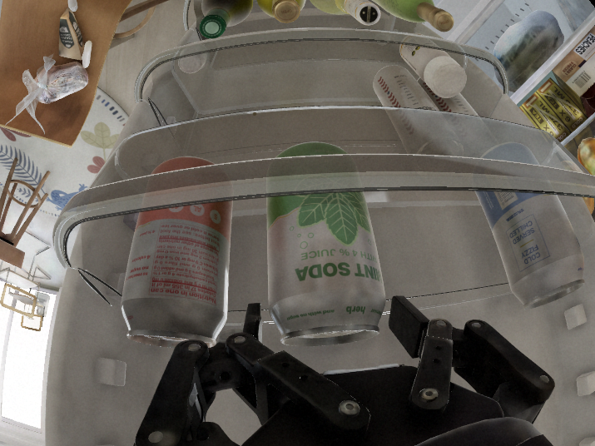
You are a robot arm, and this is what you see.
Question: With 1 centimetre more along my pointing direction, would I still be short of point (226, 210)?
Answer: Yes

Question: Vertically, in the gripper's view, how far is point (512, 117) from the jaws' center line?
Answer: Moving 16.9 centimetres up aligns it.

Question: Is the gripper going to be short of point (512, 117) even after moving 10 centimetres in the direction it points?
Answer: No

